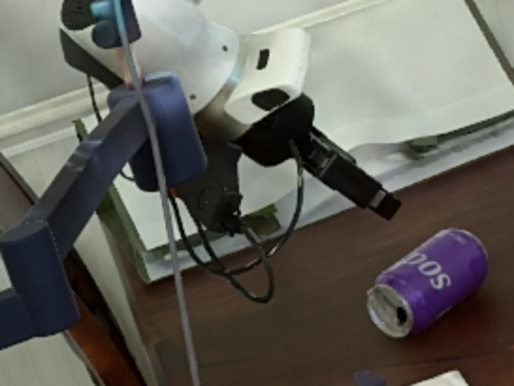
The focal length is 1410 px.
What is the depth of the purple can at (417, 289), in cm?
138.9
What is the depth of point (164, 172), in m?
0.956
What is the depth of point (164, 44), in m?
1.149
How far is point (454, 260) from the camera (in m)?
1.359
